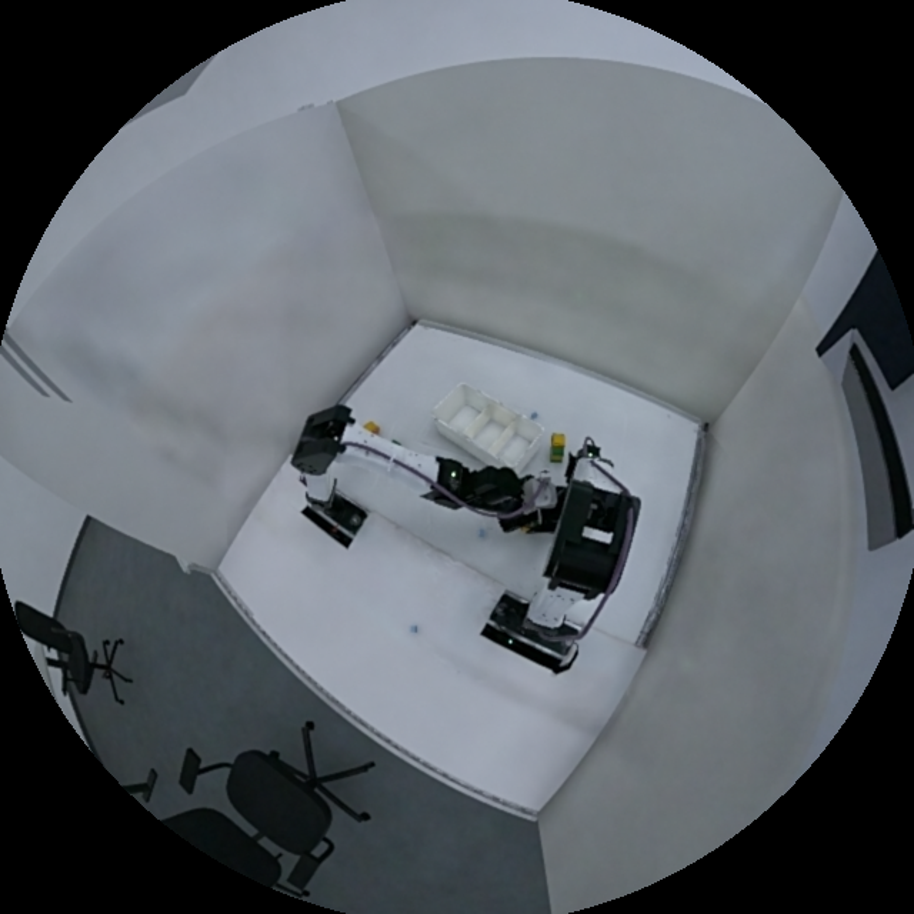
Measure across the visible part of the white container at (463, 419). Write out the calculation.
Actual size ≈ 29.4 cm
Edges: (441, 402), (532, 455)
Size in pixels = √((532 - 441)² + (455 - 402)²) = 105 px
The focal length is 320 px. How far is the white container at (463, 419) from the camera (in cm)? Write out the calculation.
Distance from the camera = focal length · actual size / size in pixels = 320 · 29.4 / 105 = 89.6 cm
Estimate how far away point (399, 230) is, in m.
0.900
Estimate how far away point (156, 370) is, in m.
0.503
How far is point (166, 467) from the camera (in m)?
0.600
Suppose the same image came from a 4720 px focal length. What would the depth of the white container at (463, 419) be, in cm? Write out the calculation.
Distance from the camera = focal length · actual size / size in pixels = 4720 · 29.4 / 105 = 1321.6 cm
